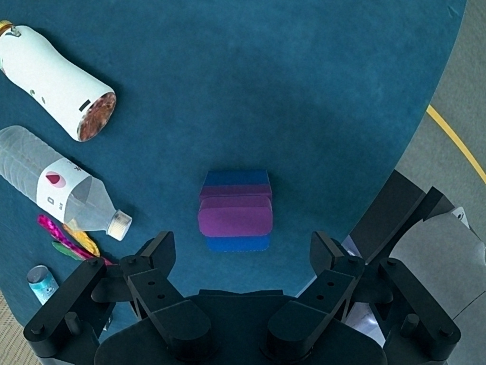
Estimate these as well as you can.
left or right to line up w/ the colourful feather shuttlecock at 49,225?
left

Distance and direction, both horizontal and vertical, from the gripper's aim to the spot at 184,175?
6.7 cm to the left and 2.5 cm up

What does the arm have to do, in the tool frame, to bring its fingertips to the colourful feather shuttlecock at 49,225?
27.6 cm to the left, 4.3 cm down and 10.4 cm forward

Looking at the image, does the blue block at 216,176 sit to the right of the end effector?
nope

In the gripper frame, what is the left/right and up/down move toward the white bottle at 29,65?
21.4 cm to the left and 15.3 cm up

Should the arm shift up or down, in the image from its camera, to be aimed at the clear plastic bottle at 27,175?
up

